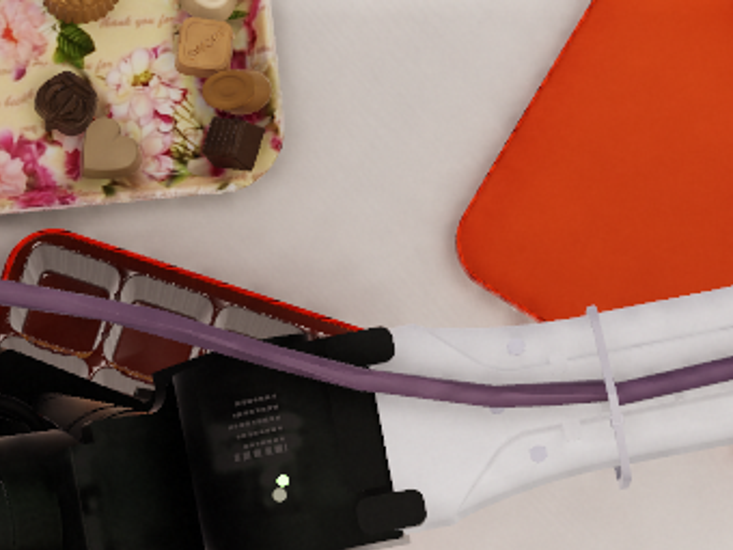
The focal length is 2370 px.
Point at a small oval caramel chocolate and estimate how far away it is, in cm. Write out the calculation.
Pixel: (246, 100)
Edge pixels: (203, 91), (271, 91)
Size in the image = 271 - 203 = 68 px
Physical size ~ 3.1 cm
Depth = focal length * physical size / size in the image = 2370 * 3.1 / 68 = 108.0 cm
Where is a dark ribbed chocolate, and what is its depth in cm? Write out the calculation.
Pixel: (236, 139)
Edge pixels: (207, 137), (258, 152)
Size in the image = sqrt((258 - 207)**2 + (152 - 137)**2) = 53 px
Physical size ~ 2.4 cm
Depth = focal length * physical size / size in the image = 2370 * 2.4 / 53 = 107.3 cm
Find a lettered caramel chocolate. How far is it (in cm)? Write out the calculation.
Pixel: (195, 52)
Edge pixels: (200, 77), (208, 19)
Size in the image = sqrt((208 - 200)**2 + (77 - 19)**2) = 59 px
Physical size ~ 2.6 cm
Depth = focal length * physical size / size in the image = 2370 * 2.6 / 59 = 104.4 cm
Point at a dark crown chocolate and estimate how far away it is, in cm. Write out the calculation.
Pixel: (67, 108)
Edge pixels: (52, 77), (81, 131)
Size in the image = sqrt((81 - 52)**2 + (131 - 77)**2) = 61 px
Physical size ~ 2.7 cm
Depth = focal length * physical size / size in the image = 2370 * 2.7 / 61 = 104.9 cm
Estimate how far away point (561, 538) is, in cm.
107.7
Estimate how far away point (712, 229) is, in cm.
110.5
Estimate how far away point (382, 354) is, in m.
0.734
